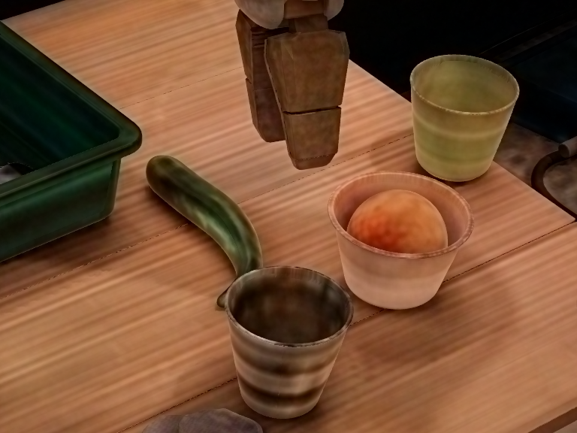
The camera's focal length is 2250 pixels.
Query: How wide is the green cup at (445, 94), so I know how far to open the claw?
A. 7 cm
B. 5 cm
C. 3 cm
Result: A.
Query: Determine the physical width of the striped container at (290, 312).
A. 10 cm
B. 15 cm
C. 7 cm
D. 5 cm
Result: C.
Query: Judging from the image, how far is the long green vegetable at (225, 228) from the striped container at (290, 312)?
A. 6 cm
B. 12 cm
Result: B.
